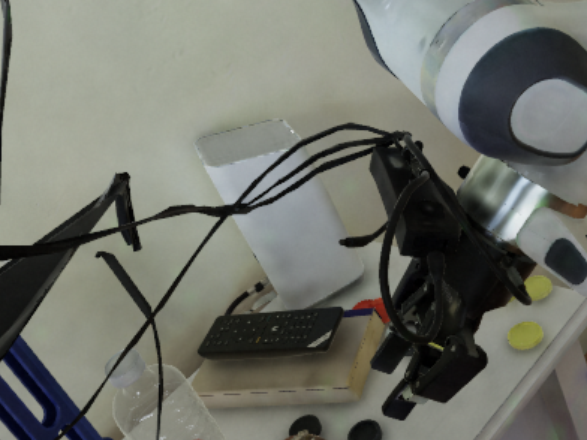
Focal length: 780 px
**Question:** Compute the depth of the surface at (157,196) in camera coordinates. Answer in centimeters. Digits only.
**Answer:** 87.8

**Question:** I'd like the distance from the camera to the black remote @ (258,343). Answer in centimeters. Digits only.
**Answer:** 80.0

**Question:** How far off is the surface at (553,324) from whoever took this picture, in centimeters? Digits only.
**Answer:** 72.1

**Question:** Measured from the camera, is the surface at (369,114) farther than the surface at (550,123)? True or false?
**Answer:** True.

**Question:** In this image, is the surface at (140,362) over 90 cm away from the camera? True or false?
**Answer:** False.

**Question:** Which of the surface at (168,274) or the surface at (330,150) is the shorter distance from the camera?
**Answer:** surface at (330,150)

